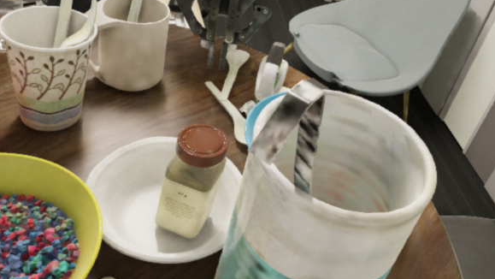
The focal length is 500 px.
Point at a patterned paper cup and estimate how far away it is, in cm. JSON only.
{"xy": [26, 38], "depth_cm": 53.4}
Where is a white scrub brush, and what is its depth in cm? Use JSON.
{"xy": [271, 84], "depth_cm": 64.3}
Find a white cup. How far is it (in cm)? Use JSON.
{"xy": [144, 45], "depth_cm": 59.4}
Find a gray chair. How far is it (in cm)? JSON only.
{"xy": [406, 10], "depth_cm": 257.3}
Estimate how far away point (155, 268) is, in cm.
44.2
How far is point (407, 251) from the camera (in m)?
0.534
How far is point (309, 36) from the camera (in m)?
2.472
